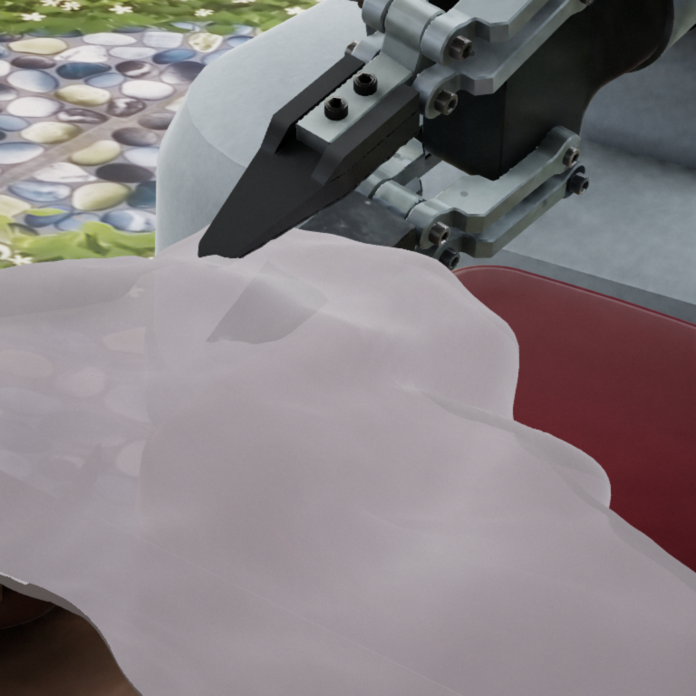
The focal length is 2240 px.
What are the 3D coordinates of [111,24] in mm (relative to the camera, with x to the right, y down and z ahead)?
(-223, -306, 2113)

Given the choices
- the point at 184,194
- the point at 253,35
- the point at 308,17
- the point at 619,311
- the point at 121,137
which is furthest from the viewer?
the point at 253,35

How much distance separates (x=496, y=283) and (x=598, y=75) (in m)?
0.49

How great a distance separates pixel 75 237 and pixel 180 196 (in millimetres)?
459

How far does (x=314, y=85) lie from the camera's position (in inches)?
19.25

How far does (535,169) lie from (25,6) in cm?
166.4

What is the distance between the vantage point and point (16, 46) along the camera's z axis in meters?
2.05

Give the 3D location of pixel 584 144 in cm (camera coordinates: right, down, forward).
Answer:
(12.8, -11.0, 120.8)

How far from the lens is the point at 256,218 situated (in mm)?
473

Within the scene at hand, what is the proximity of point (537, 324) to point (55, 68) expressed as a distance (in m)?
1.08

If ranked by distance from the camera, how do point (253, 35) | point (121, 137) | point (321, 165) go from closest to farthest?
point (321, 165), point (121, 137), point (253, 35)

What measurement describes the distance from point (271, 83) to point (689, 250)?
286 mm

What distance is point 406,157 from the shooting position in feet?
1.77

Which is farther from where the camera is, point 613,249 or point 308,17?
point 308,17

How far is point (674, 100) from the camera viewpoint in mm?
1180

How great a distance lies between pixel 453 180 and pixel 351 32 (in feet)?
0.68

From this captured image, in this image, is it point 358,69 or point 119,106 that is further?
point 119,106

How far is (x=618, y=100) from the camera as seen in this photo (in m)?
1.19

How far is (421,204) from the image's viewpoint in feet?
1.73

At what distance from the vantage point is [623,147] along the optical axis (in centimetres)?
120.3

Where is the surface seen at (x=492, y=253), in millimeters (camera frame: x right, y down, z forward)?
(35, -23, 543)

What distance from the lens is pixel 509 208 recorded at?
538mm

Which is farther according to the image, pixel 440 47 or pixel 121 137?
pixel 121 137
